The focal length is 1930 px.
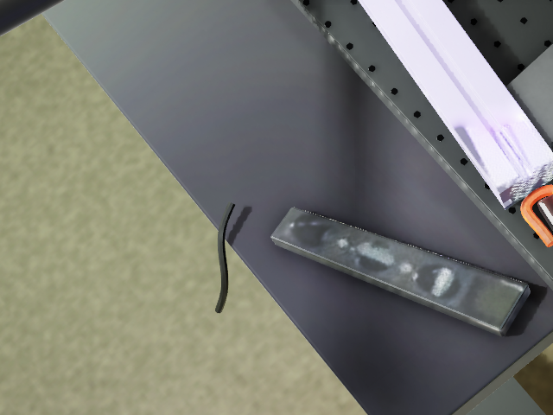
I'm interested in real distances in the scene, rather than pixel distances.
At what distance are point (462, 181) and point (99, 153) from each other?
99.9cm

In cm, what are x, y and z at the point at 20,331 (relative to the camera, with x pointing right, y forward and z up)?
(-29.1, 219.0, -14.1)

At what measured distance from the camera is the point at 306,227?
1.34 metres

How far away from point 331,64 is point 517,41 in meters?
0.14

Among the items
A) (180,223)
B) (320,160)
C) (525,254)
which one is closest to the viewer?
(525,254)

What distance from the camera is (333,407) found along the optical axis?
2.07 m

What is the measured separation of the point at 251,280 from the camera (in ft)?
7.03

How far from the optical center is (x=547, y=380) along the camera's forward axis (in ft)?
6.63

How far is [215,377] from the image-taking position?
211.3 centimetres

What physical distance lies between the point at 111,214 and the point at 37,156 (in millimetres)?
125

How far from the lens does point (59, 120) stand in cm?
227.3

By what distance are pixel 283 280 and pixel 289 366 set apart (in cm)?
75.6

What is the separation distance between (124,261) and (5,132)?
232 mm

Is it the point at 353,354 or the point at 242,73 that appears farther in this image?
the point at 242,73

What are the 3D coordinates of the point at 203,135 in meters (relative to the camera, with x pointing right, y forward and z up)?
(-0.053, 1.405, 0.053)

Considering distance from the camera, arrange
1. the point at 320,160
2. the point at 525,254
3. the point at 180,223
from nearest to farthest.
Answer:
the point at 525,254 → the point at 320,160 → the point at 180,223

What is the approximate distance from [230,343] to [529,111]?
2.933 feet

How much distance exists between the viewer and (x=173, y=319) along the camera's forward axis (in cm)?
214.9

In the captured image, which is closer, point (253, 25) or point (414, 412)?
point (414, 412)

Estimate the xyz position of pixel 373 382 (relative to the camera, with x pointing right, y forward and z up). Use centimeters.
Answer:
(6.6, 130.8, -11.9)

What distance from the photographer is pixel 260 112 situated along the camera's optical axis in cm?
140.0

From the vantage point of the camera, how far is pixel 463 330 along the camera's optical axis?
1306mm
